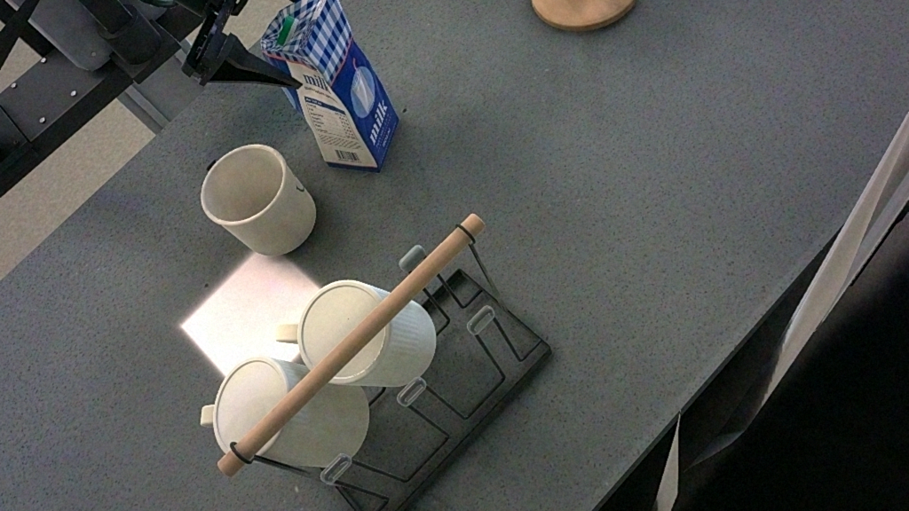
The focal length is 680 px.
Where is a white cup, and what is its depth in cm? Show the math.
Position in the image: (242, 192)
Edge pixels: (223, 156), (291, 250)
Span in the image = √((291 − 223)² + (250 − 156)²) = 116 px
Real span ≈ 12.1 cm
Distance from the camera = focal length × real span ÷ span in the image = 680 × 12.1 ÷ 116 = 70.9 cm
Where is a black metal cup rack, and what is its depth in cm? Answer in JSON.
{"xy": [250, 447], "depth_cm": 46.9}
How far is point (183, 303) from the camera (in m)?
0.756
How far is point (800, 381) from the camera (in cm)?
136.2
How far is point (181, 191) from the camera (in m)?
0.829
